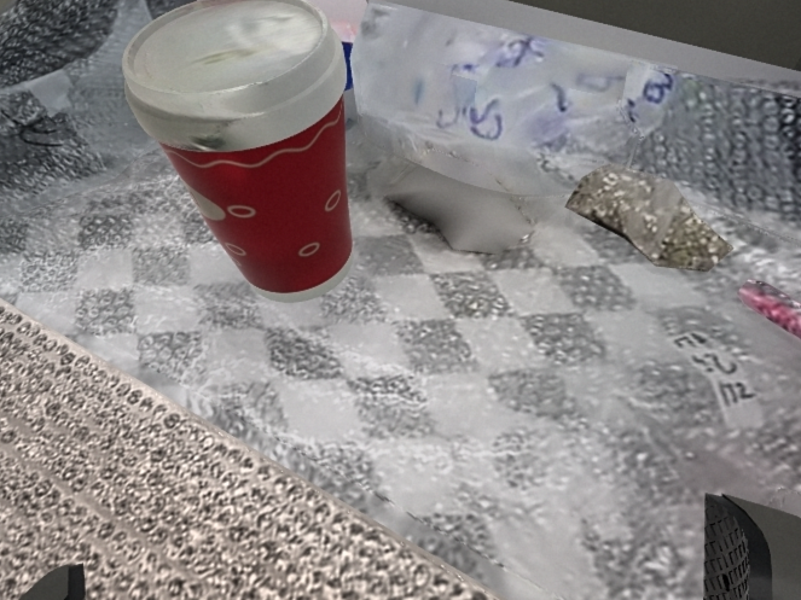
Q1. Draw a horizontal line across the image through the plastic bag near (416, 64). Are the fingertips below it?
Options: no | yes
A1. yes

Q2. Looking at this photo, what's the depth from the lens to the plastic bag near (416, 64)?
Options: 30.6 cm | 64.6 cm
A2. 30.6 cm

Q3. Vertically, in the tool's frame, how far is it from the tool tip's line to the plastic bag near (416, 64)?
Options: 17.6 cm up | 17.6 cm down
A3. 17.6 cm up

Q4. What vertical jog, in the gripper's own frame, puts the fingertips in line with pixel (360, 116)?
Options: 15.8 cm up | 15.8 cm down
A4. 15.8 cm up

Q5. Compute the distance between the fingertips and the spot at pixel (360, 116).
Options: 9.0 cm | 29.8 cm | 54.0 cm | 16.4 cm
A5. 29.8 cm

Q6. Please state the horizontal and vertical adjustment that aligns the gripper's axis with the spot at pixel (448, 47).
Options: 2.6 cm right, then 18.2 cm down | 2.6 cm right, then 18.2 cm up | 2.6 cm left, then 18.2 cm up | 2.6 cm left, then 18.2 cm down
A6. 2.6 cm right, then 18.2 cm up

